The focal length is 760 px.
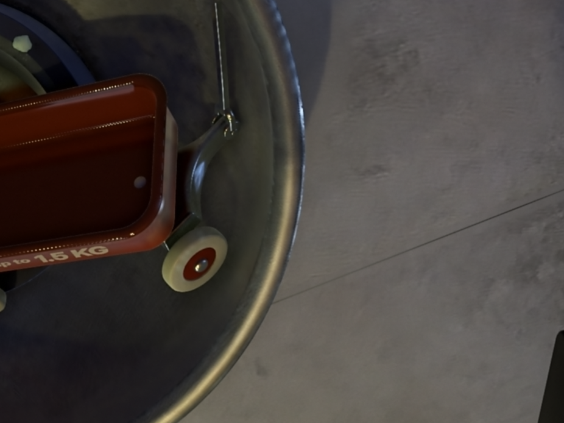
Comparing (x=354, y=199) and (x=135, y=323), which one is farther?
(x=354, y=199)

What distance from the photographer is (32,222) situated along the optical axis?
220 millimetres

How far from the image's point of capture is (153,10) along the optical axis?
23.7 cm

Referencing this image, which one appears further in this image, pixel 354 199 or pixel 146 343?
pixel 354 199

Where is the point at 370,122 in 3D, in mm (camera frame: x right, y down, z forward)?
(32, -32, 276)

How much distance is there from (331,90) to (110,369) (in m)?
0.122

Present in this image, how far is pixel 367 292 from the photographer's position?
294mm

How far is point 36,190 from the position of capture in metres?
0.225

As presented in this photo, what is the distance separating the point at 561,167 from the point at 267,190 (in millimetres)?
134

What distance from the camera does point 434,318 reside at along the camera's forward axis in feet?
0.984

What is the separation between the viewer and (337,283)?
11.48 inches

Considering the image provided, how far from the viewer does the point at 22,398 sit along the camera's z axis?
0.242m

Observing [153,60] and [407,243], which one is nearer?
[153,60]

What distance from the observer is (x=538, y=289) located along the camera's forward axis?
301 mm

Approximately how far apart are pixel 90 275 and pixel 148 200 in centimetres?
6.7

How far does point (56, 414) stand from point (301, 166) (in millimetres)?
113

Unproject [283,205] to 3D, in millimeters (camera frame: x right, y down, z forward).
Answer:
(0, -2, 201)
